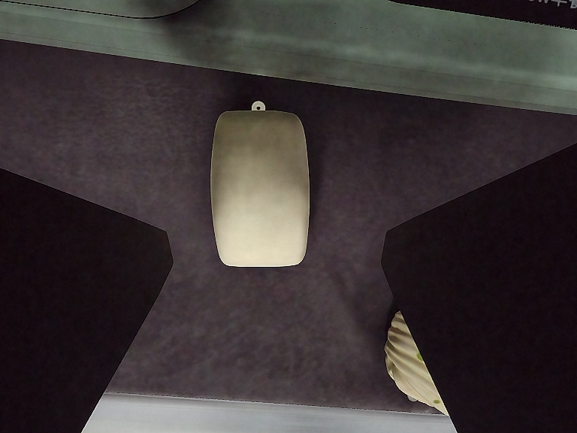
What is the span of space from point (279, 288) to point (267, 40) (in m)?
0.106

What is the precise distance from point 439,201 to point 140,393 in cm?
17.3

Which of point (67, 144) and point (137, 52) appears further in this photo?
point (67, 144)

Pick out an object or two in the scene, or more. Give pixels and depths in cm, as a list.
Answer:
- plain cream bun (250,181): 10.9 cm

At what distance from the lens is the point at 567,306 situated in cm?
3.4

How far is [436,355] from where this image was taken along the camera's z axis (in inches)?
2.45

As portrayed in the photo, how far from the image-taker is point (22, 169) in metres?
0.147

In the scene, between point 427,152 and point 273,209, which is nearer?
point 273,209

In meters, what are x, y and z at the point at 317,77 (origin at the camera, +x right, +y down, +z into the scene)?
(0.010, -0.048, 0.112)

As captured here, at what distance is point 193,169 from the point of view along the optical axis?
0.150m

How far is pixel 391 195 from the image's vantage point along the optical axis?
0.156m

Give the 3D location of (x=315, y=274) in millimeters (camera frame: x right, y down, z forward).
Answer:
(13, 28, 156)

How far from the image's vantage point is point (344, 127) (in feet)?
0.500

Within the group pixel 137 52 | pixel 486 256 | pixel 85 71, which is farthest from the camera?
pixel 85 71

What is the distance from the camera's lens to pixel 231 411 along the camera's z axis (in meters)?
0.160

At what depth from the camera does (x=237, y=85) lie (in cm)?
14.9

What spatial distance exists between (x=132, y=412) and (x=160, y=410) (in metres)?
0.013

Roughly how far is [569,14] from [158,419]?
0.226m
